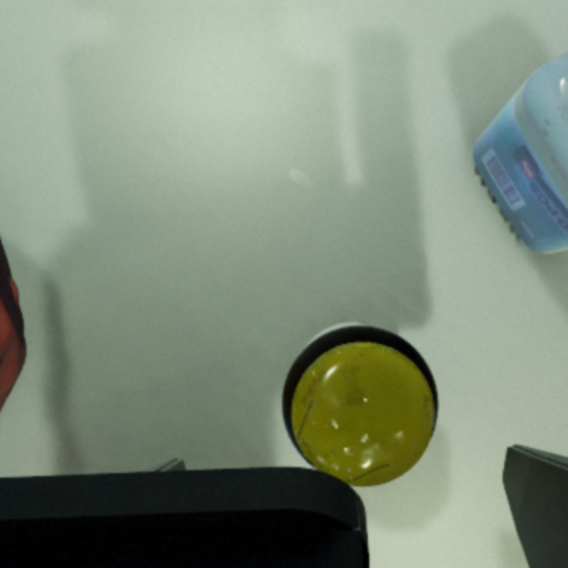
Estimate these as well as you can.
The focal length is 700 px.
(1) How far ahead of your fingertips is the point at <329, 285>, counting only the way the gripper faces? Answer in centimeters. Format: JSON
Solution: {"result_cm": 14.3}
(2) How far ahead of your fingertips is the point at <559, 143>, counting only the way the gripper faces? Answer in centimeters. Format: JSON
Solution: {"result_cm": 9.1}
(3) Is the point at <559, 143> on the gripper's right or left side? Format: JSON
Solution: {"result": "right"}
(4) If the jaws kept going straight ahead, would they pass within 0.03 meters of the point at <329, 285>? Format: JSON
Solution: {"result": false}
